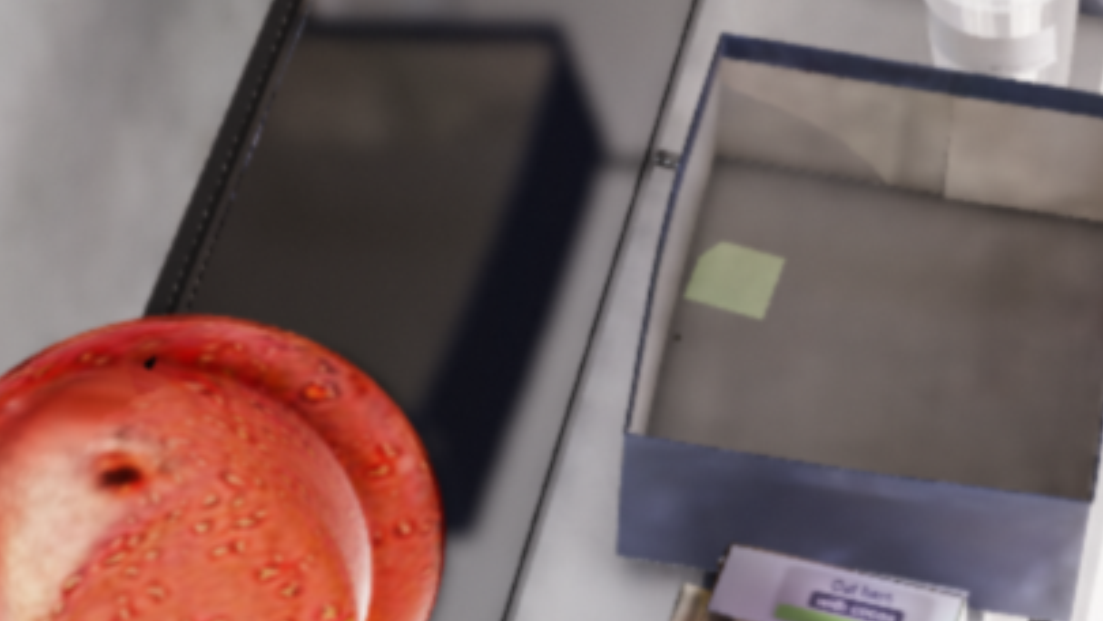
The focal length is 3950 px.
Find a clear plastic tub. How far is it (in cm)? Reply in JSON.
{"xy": [962, 36], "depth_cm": 245.5}
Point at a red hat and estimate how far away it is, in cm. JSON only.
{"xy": [85, 494], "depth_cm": 157.4}
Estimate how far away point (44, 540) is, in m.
1.573
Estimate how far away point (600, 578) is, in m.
2.290
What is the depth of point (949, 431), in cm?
235.0
